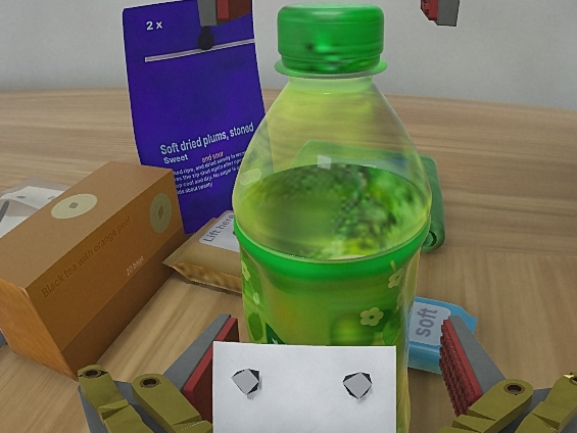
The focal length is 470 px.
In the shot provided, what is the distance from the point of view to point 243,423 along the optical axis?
0.065 meters

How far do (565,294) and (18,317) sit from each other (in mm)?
358

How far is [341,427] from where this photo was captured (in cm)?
6.3

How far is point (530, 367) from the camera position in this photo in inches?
9.48

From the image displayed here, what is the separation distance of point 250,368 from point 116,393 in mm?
76

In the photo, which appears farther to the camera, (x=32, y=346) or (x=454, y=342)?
(x=32, y=346)

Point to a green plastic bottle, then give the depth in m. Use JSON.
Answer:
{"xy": [354, 253], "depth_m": 0.122}

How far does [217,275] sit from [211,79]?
165 mm

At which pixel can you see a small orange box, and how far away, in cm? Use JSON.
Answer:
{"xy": [58, 292], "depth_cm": 23.6}

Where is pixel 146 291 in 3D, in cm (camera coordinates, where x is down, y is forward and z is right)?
(5.3, 31.9, -10.1)

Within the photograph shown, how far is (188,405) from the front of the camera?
0.112 meters

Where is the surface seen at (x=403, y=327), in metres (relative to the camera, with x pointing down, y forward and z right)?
(0.037, 0.147, 0.037)

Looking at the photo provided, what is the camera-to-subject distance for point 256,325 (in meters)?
0.162

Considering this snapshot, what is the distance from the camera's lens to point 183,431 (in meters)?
0.101

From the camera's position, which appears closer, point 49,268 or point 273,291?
point 273,291

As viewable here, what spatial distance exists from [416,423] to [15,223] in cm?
40.2

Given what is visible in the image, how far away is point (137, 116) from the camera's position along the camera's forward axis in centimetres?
36.0

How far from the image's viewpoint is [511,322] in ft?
0.905

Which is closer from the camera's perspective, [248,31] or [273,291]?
[273,291]
